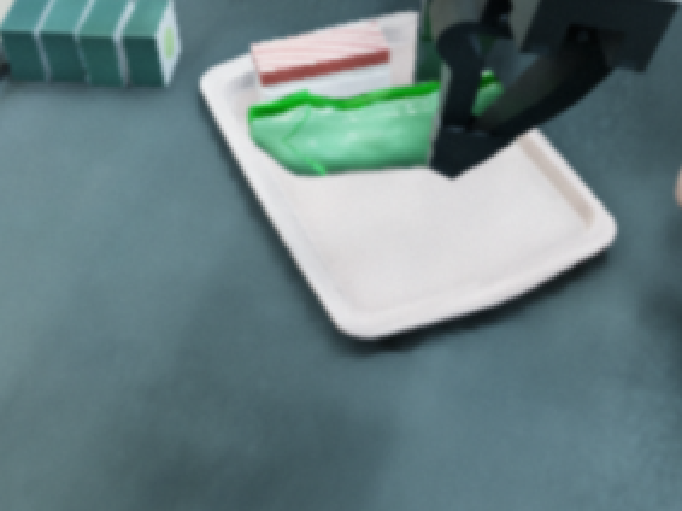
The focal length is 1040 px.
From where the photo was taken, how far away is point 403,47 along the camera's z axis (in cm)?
61.3

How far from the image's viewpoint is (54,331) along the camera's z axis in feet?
1.577

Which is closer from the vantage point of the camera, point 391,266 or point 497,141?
point 497,141

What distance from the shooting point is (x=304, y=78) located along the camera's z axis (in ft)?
1.828

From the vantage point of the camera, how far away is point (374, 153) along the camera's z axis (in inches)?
13.94

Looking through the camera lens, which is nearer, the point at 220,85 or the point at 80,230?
the point at 80,230

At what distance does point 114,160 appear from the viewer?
558 millimetres

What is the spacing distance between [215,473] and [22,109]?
267mm

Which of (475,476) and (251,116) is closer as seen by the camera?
(251,116)

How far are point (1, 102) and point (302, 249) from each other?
0.219 meters

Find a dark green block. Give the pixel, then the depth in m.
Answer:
[27,25], 0.581 m

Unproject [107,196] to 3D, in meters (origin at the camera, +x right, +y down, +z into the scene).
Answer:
(-0.119, -0.031, 0.539)

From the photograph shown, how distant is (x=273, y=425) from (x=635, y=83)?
0.297 meters

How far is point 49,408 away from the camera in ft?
1.485

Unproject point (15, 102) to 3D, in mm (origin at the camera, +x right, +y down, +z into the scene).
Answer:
(-184, -87, 594)

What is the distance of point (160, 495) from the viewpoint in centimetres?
42.3

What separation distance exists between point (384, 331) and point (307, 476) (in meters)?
0.071

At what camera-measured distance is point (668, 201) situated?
1.707 ft
